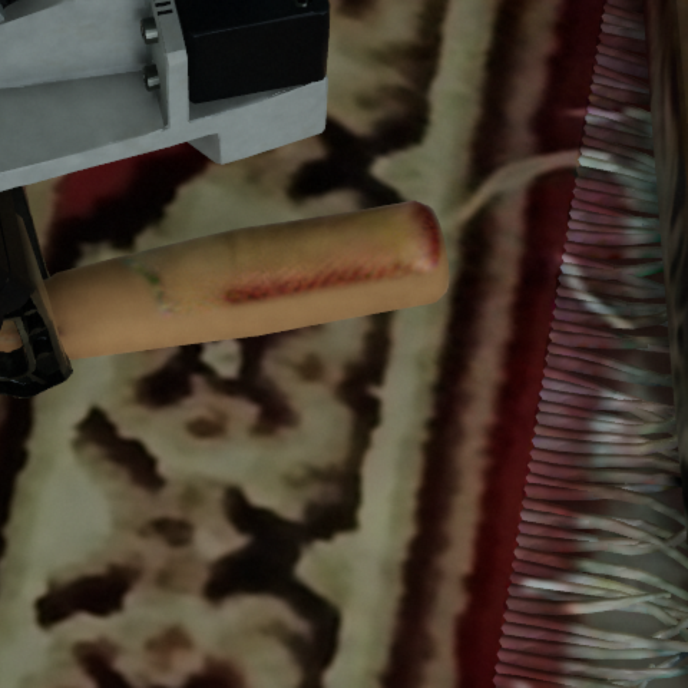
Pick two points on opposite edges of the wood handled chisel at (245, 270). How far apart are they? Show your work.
Physical size: about 2.6 cm
Endpoints: (238, 227), (257, 335)
Apparent size = sqrt((257 - 238)^2 + (335 - 227)^2) = 110 px
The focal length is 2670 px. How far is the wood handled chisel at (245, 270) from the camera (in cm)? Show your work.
Distance = focal length * physical size / apparent size = 2670 * 2.6 / 110 = 63.1 cm
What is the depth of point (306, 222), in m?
0.632
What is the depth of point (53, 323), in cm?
59.3
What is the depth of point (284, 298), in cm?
62.4
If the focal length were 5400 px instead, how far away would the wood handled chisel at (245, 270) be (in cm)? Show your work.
Distance = focal length * physical size / apparent size = 5400 * 2.6 / 110 = 127.6 cm
